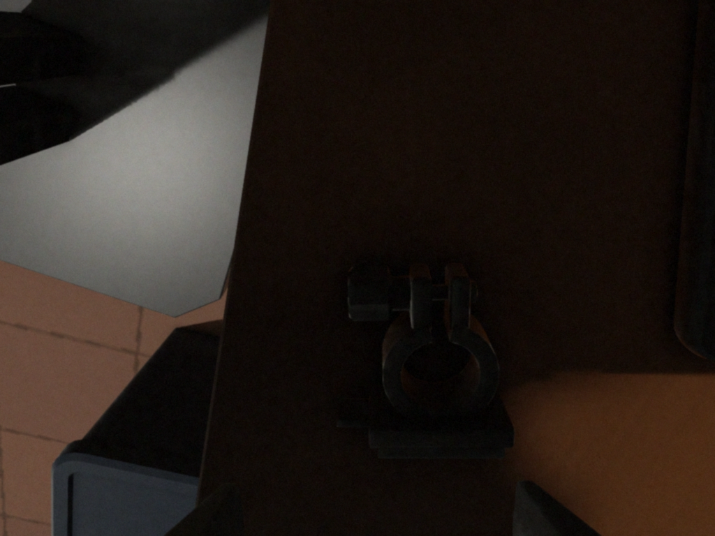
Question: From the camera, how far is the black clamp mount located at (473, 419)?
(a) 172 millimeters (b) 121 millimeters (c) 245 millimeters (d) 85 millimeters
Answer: b

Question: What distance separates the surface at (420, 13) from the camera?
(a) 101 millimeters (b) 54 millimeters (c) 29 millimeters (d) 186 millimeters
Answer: a

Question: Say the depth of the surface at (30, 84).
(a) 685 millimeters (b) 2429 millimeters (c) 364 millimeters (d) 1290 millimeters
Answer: a

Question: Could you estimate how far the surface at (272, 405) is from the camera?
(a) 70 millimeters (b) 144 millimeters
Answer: b

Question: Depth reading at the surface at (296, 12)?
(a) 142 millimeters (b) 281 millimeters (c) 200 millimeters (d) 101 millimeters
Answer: d

